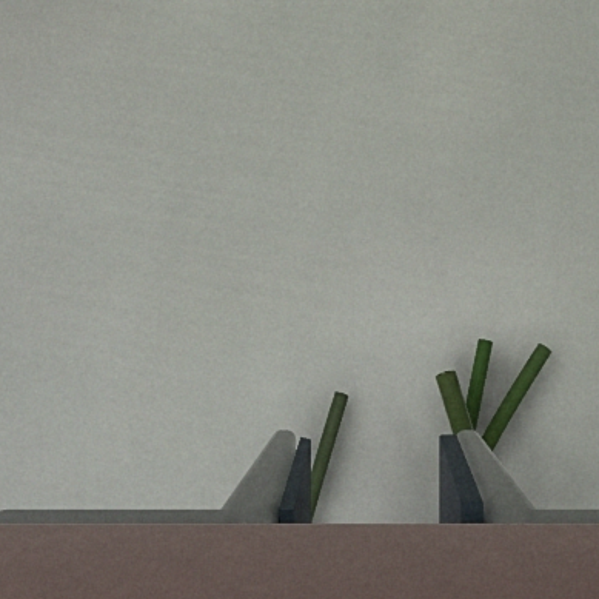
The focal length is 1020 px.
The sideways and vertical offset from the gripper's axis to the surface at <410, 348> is 1.0 centimeters right and 1.2 centimeters up.
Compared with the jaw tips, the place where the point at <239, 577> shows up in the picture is lower.
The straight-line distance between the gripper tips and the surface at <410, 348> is 10.6 centimeters.
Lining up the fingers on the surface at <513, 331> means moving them 3.9 centimeters right and 1.7 centimeters up.
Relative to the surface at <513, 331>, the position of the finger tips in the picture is lower.
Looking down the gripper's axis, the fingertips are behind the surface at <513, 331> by 10.2 centimeters.
